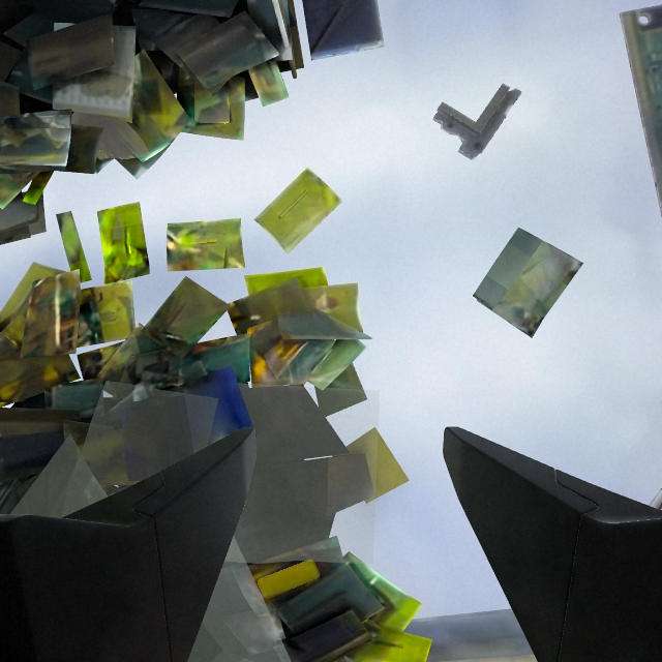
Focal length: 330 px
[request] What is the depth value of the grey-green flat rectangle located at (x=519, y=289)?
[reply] ~7 in
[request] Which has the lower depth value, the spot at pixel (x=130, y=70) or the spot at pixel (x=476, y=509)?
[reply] The spot at pixel (x=476, y=509)
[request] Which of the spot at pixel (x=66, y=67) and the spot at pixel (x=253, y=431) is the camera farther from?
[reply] The spot at pixel (x=66, y=67)
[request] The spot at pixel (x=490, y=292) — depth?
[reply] ~7 in
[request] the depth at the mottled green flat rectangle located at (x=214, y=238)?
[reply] ~7 in
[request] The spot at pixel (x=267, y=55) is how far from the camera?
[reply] ~6 in
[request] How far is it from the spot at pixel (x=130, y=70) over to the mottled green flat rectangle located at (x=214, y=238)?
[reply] ~3 in
